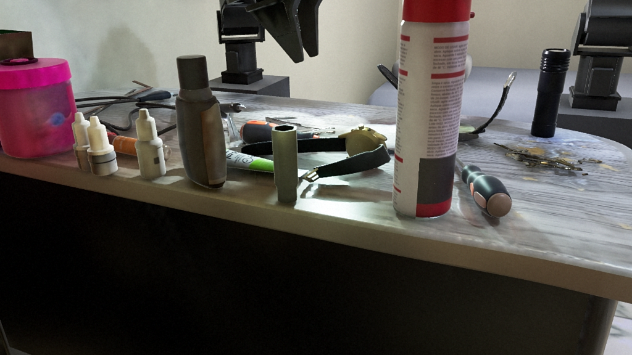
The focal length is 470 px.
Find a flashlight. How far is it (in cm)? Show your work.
Pixel: (553, 77)
Edge pixels: (540, 137), (557, 48)
Apparent size = sqrt((557 - 540)^2 + (137 - 48)^2) = 91 px
Real size ≈ 10.6 cm
Depth = focal length * real size / apparent size = 470 * 10.6 / 91 = 54.7 cm
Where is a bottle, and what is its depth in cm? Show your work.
Pixel: (199, 108)
Edge pixels: (196, 90), (206, 187)
Apparent size = sqrt((206 - 196)^2 + (187 - 90)^2) = 98 px
Real size ≈ 9.4 cm
Depth = focal length * real size / apparent size = 470 * 9.4 / 98 = 45.1 cm
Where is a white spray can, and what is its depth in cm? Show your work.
Pixel: (447, 44)
Edge pixels: (425, 220), (435, 22)
Apparent size = sqrt((435 - 425)^2 + (220 - 22)^2) = 198 px
Real size ≈ 15.6 cm
Depth = focal length * real size / apparent size = 470 * 15.6 / 198 = 37.0 cm
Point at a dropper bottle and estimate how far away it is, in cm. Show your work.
Pixel: (146, 155)
Edge pixels: (148, 141), (153, 178)
Apparent size = sqrt((153 - 148)^2 + (178 - 141)^2) = 37 px
Real size ≈ 4.0 cm
Depth = focal length * real size / apparent size = 470 * 4.0 / 37 = 50.8 cm
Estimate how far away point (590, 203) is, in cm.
42.0
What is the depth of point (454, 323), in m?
0.43
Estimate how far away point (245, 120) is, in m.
0.69
